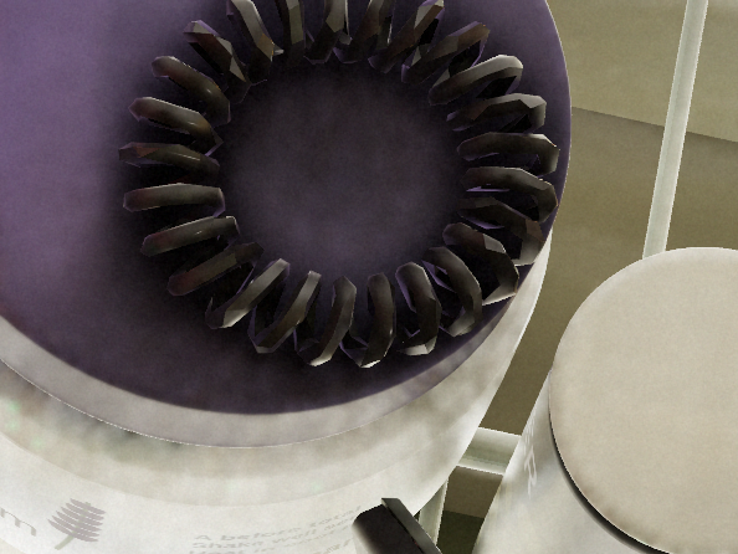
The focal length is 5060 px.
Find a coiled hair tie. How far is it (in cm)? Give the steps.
Position in the image: (497, 103)
Endpoints: (165, 183), (551, 183)
Apparent size = 551 - 165 = 386 px
True size: about 4.8 cm
Depth = focal length * true size / apparent size = 5060 * 4.8 / 386 = 62.9 cm
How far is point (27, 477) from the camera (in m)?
0.67
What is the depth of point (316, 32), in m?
0.65
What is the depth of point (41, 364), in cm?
64.1
